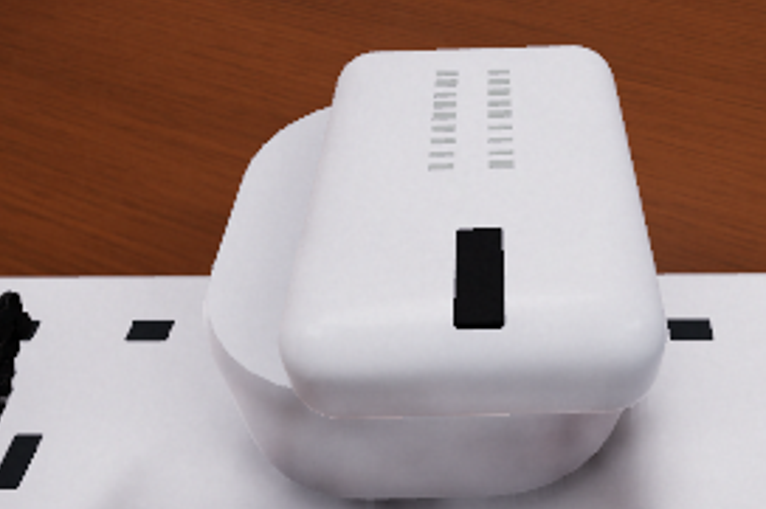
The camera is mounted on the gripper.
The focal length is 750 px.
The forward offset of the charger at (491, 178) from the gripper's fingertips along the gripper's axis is 8 millimeters.
